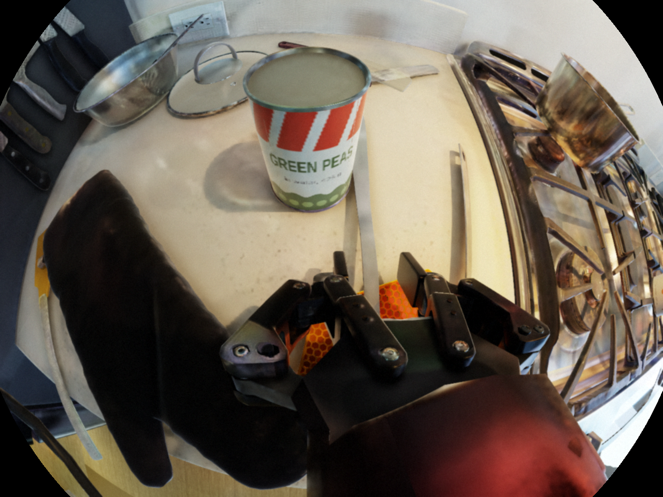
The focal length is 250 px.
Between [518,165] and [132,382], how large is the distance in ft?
1.33

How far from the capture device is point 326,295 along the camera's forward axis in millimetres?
118

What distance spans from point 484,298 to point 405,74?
0.34 metres

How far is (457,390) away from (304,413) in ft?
0.14

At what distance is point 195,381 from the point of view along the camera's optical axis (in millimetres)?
122

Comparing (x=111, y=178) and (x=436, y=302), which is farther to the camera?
(x=111, y=178)

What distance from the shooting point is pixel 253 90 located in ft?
0.38

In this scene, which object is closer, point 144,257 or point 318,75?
point 318,75

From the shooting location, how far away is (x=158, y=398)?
0.417 feet

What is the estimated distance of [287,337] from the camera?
102 mm

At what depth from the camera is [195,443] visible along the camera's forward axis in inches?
4.53

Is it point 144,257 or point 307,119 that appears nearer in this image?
point 307,119

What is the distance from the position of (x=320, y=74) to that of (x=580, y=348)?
43.9cm

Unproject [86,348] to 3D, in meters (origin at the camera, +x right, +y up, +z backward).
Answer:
(-0.205, -0.084, -0.122)

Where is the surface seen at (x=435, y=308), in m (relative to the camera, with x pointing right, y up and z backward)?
(0.043, -0.025, -0.094)

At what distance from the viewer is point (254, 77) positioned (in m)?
0.12

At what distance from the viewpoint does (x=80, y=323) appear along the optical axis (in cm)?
12.8
